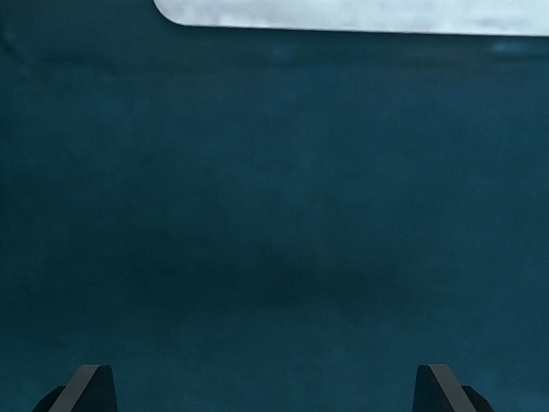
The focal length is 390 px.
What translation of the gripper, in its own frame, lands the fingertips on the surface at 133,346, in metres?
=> 0.060 metres to the left, 0.028 metres down, 0.050 metres forward
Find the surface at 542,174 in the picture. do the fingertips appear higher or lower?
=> Lower
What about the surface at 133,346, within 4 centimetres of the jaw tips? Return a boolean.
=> False
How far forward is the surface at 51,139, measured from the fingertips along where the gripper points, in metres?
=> Roughly 0.051 metres
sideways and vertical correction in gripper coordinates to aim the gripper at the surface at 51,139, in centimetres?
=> 8.1 centimetres to the left, 6.3 centimetres up
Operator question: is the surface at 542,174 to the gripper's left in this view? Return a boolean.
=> False
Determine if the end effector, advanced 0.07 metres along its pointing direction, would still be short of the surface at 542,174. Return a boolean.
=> False
